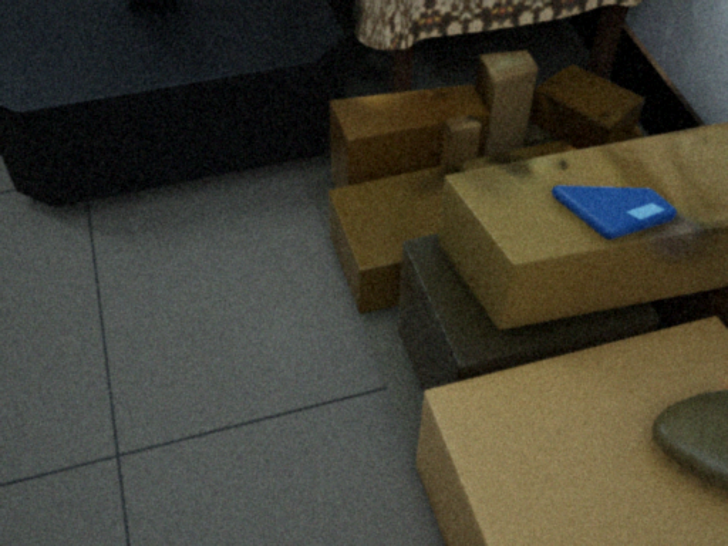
Point x=475, y=151 has a depth from the camera of 1.40 meters.
From the look of it, point x=720, y=157 is 1.08 meters from the camera.
Comparing point x=393, y=425 with point x=290, y=97, the object at greater depth is point x=290, y=97.
